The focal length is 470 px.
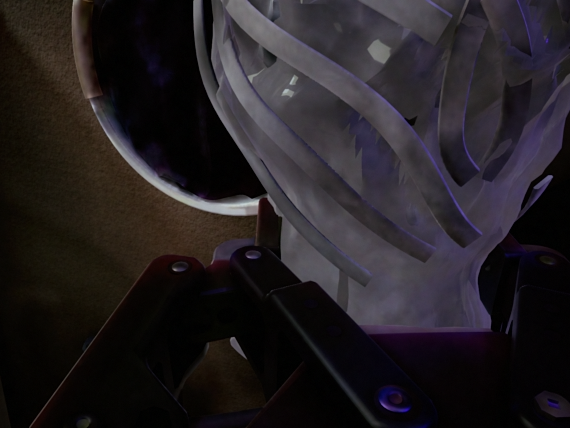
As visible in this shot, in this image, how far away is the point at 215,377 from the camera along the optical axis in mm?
1330

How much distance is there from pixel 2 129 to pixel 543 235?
1.274m

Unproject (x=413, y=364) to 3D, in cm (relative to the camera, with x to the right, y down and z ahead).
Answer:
(2.5, 2.9, 9.1)

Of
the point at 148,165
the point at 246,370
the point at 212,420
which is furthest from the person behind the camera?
the point at 246,370

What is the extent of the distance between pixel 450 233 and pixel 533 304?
23 mm

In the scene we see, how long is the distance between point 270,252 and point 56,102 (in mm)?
1178

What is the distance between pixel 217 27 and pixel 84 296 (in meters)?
1.408

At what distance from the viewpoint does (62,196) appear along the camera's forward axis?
1245 mm

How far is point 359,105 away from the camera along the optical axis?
0.096m

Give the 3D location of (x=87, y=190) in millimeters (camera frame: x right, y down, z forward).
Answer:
(-505, -60, 1209)

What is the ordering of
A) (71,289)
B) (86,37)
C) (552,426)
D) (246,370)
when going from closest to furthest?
(552,426) < (86,37) < (246,370) < (71,289)

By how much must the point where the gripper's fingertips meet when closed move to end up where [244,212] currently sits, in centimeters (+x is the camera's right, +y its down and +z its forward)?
(-8.8, -0.3, 49.8)

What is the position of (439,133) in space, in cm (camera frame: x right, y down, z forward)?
(3.2, -1.7, 9.8)

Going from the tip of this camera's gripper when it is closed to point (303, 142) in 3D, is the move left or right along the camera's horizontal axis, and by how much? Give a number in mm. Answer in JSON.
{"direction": "left", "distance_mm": 25}

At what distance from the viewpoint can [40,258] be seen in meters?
1.369

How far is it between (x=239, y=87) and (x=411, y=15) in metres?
0.042

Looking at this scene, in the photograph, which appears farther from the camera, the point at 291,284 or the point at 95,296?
the point at 95,296

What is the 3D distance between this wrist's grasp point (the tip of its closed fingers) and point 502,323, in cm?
5.9

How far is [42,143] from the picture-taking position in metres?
1.195

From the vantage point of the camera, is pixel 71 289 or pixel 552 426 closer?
pixel 552 426

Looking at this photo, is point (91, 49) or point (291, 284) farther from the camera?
point (91, 49)

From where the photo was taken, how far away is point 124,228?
4.002ft

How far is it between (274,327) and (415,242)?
44mm

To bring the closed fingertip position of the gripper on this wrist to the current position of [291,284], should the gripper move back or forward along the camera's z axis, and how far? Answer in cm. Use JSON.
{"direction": "back", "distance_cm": 6.4}

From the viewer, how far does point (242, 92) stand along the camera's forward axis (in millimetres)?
110

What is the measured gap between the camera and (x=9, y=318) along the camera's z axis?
5.017 feet

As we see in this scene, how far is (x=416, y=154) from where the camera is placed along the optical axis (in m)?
0.098
